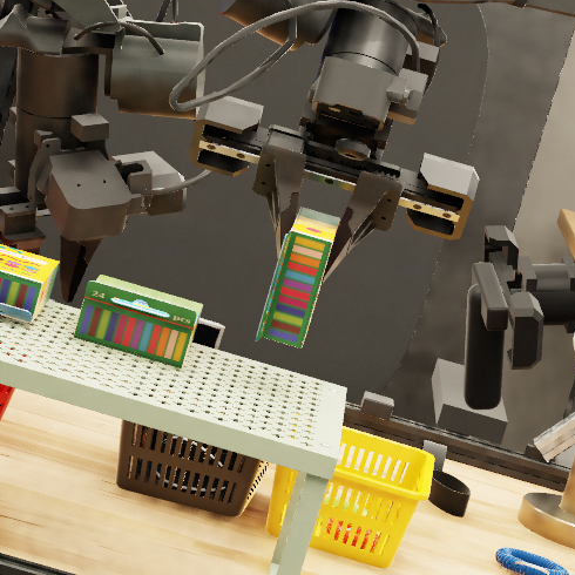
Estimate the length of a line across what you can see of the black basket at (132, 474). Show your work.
Actual span ≈ 9.9 cm
Edges: (118, 453), (254, 492)
Span in pixels = sqrt((254 - 118)^2 + (492 - 453)^2) = 141 px
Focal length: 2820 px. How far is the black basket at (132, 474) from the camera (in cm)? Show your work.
Distance from the camera = focal length * actual span / span in pixels = 2820 * 9.9 / 141 = 198.0 cm
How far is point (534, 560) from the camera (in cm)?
210.7
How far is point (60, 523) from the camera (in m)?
1.84
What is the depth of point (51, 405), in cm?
216.6
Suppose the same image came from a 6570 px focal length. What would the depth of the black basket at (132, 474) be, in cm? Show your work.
Distance from the camera = focal length * actual span / span in pixels = 6570 * 9.9 / 141 = 461.3 cm
